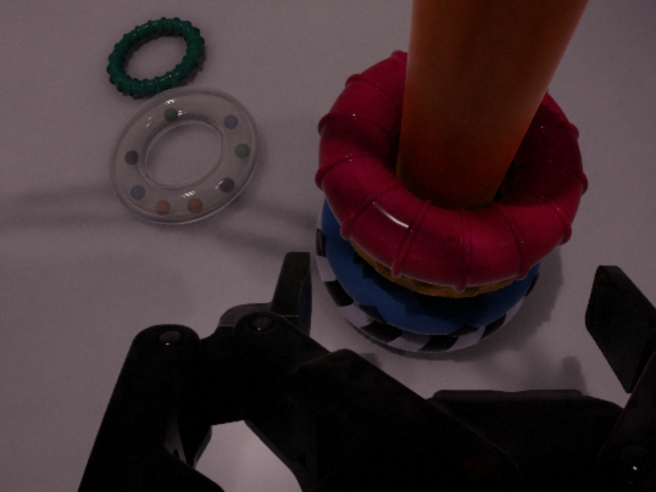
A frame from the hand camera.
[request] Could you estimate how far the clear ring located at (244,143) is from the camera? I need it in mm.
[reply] 273 millimetres
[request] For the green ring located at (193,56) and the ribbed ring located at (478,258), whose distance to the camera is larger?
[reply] The green ring
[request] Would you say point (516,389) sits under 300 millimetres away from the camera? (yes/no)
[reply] Yes
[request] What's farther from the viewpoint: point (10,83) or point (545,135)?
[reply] Point (10,83)
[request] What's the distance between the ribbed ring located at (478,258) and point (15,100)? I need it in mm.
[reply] 322 millimetres
